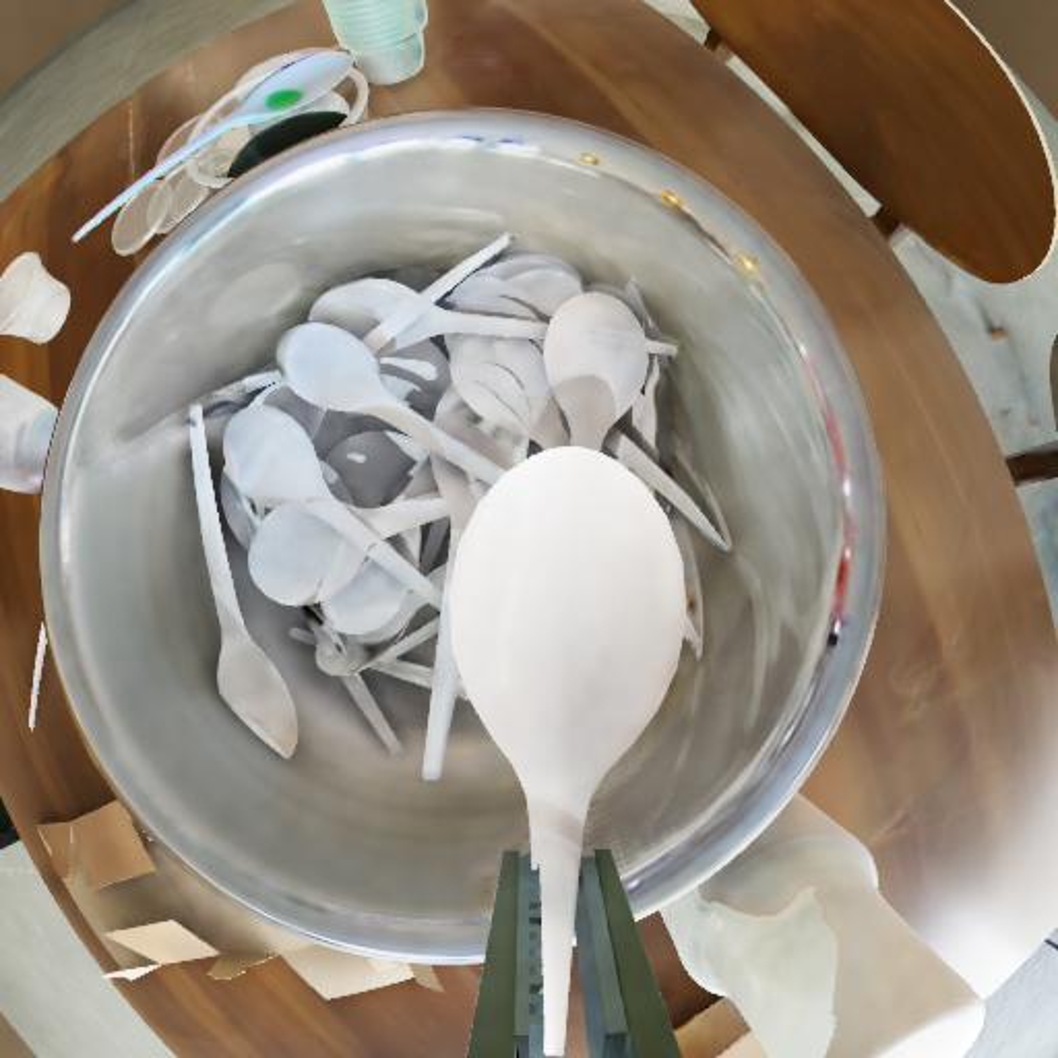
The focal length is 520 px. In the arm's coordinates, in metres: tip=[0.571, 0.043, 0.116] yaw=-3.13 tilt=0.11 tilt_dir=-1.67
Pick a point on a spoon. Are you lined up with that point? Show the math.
Spoon: pixel (292, 87)
Where the gripper would land: (538, 731)
Offset right in the picture ≈ -0.122 m
Offset up in the picture ≈ 0.305 m
Picture right, in the arm's axes = (cos(yaw), sin(yaw)) = (cos(-3.13), sin(-3.13)) = (-1.000, -0.012)
Picture up, in the arm's axes = (-sin(yaw), cos(yaw)) = (0.012, -1.000)
Move = offset right × picture right + offset up × picture up = -0.122 × (-1.000, -0.012) + 0.305 × (0.012, -1.000) = (0.126, -0.304) m
New position = tip + move = (0.571, 0.043) + (0.126, -0.304) = (0.697, -0.261) m
Length of the move = √(0.126² + (-0.304)²) = 0.329 m
Lined up (within 0.02 m)? 0.329 ≥ 0.02, so no
